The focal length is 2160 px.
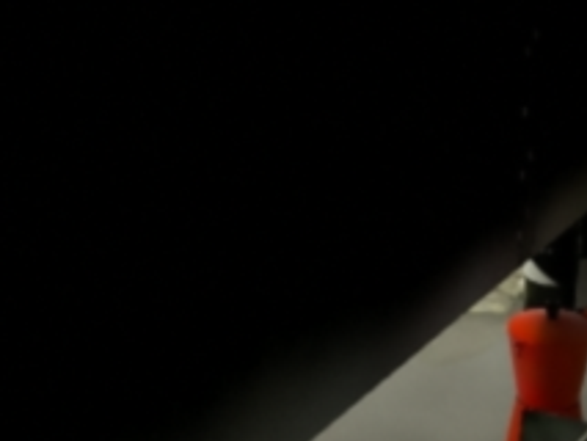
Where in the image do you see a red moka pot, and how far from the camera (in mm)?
(538,354), 2469 mm

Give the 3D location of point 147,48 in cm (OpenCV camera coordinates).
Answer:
(-9.1, -10.8, 136.0)

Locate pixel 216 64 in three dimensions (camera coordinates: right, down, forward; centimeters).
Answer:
(-5.1, -10.3, 143.7)

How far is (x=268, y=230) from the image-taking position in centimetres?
154.5

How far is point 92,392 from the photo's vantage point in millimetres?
1384

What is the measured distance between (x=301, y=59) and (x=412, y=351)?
36.1cm

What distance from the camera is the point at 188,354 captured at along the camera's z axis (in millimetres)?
1481

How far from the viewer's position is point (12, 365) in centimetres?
130.0

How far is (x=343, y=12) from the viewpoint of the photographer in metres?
1.578

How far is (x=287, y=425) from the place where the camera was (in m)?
1.633

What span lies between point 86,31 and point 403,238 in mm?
512

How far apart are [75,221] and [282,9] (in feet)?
0.847

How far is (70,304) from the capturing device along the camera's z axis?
4.401 feet

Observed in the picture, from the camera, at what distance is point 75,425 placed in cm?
137.4
